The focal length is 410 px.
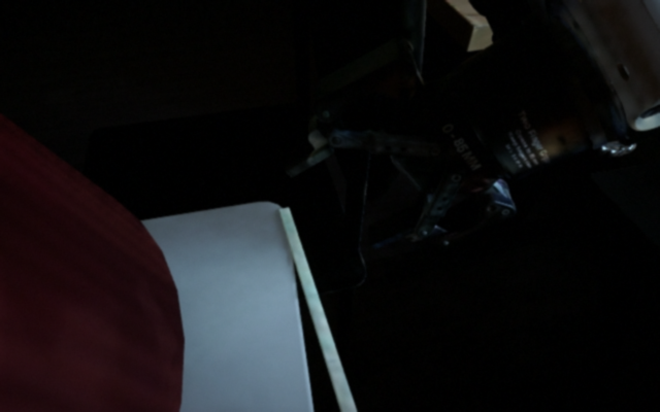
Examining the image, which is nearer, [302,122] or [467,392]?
[302,122]

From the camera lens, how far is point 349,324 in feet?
2.203

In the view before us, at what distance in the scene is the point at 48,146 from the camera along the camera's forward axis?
4.789ft

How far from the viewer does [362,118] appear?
0.254 m

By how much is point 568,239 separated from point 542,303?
0.260m

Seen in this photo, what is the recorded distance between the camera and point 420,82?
0.718 ft

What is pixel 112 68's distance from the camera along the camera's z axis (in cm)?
181.4

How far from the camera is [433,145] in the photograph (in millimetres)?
231

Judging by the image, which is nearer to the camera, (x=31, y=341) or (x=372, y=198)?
(x=31, y=341)

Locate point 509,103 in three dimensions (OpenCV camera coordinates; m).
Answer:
(0.087, -0.050, 0.198)

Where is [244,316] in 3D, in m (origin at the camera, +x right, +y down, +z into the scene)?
(-0.069, 0.089, 0.330)

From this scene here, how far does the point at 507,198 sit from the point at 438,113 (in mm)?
88

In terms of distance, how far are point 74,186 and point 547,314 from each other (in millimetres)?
1168

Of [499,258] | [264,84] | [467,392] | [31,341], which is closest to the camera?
[31,341]

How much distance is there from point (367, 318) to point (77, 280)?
998 millimetres

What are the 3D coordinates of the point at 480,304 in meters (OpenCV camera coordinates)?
(0.393, 0.258, 1.072)

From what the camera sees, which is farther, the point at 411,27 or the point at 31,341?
the point at 411,27

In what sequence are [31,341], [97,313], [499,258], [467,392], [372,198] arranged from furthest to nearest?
1. [499,258]
2. [467,392]
3. [372,198]
4. [97,313]
5. [31,341]

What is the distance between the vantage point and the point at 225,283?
0.350 meters

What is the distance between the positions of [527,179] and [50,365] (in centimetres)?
95.4

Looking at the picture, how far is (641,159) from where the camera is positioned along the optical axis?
3.376 feet

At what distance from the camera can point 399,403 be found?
35.71 inches

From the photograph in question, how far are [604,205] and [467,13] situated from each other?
28.1 centimetres
